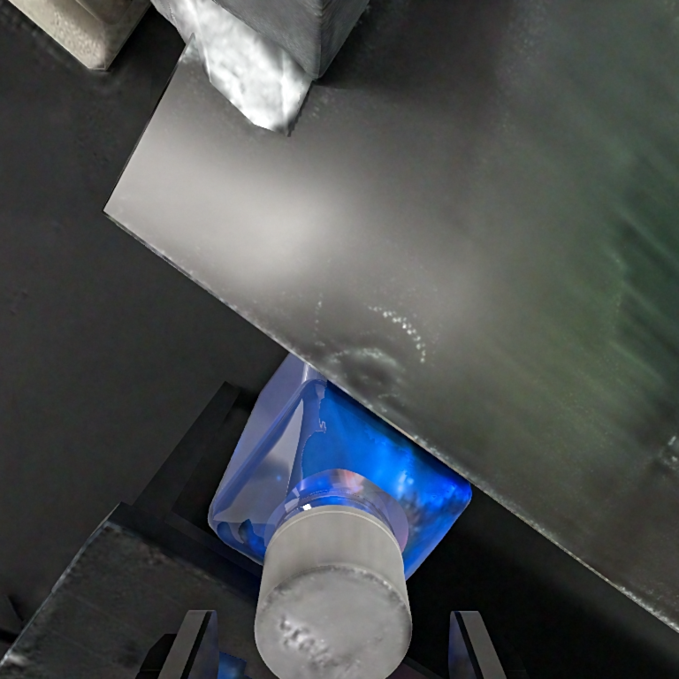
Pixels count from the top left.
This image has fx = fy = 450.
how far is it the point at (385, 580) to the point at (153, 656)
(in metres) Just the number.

0.059

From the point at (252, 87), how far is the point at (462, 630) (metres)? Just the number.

0.147

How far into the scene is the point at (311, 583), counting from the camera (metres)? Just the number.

0.107

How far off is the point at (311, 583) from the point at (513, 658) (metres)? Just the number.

0.052

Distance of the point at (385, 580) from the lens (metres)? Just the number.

0.108

